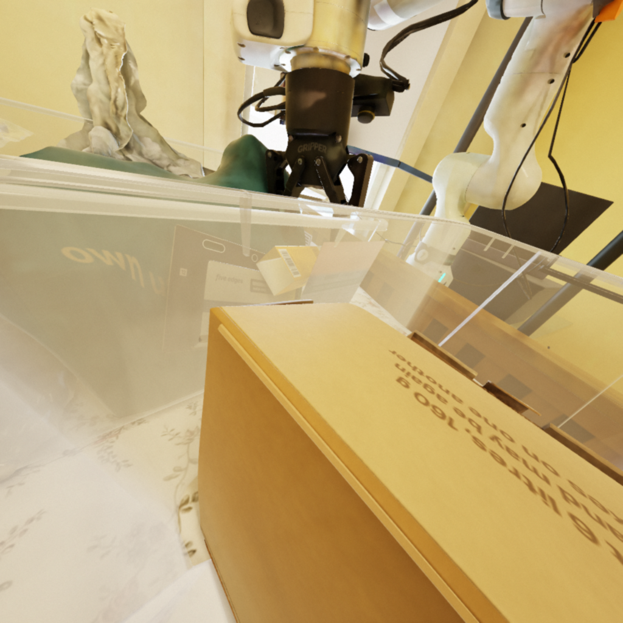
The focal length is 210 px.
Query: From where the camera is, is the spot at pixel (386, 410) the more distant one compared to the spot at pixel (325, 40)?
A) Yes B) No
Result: B
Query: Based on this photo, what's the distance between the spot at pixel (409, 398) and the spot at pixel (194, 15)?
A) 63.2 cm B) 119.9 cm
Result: B
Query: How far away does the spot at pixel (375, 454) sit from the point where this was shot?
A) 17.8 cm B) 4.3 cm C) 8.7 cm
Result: B
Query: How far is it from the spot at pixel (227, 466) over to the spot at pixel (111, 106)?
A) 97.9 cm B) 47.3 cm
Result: B
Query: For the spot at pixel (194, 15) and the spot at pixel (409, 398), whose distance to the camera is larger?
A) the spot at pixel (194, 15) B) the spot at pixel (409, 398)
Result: A
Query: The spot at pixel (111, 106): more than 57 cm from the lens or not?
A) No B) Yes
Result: A
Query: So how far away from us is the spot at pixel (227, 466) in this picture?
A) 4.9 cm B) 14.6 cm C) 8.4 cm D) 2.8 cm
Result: C
